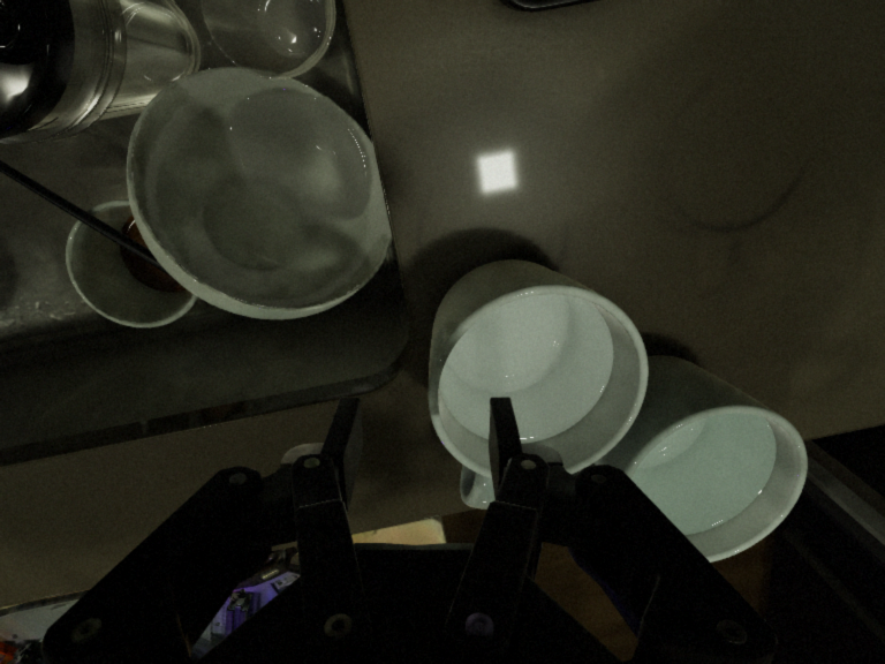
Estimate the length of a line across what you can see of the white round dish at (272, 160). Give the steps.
Actual span ≈ 16.7 cm
Edge pixels: (228, 66), (281, 319)
Span in pixels = √((281 - 228)² + (319 - 66)²) = 258 px
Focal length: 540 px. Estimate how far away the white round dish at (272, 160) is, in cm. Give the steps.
Distance = focal length · actual span / span in pixels = 540 · 16.7 / 258 = 35.0 cm
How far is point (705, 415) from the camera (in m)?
0.230
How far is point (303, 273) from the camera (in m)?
0.387
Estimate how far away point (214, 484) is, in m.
0.142
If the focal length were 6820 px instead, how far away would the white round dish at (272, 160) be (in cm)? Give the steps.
Distance = focal length · actual span / span in pixels = 6820 · 16.7 / 258 = 441.4 cm
